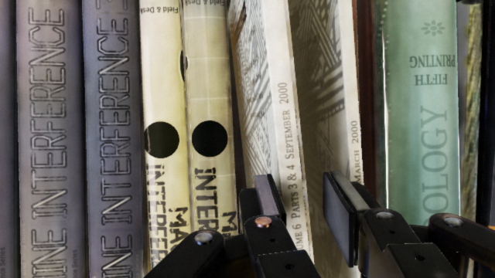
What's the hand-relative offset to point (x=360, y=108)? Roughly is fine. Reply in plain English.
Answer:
Should be 5 cm right, 2 cm up and 7 cm forward.
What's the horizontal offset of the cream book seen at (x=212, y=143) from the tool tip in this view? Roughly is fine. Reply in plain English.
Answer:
Roughly 4 cm left for the cream book seen at (x=212, y=143).
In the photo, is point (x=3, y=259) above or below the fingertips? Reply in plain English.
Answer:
Point (x=3, y=259) appears below the fingertips in the photo.
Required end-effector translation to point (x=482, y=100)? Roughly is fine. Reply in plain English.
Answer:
13 cm right, 2 cm up and 7 cm forward, relative to the hand.
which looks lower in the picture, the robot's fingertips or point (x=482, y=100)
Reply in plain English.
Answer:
The robot's fingertips are lower in the picture.
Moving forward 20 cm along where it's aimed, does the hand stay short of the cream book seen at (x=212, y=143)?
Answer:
Nope
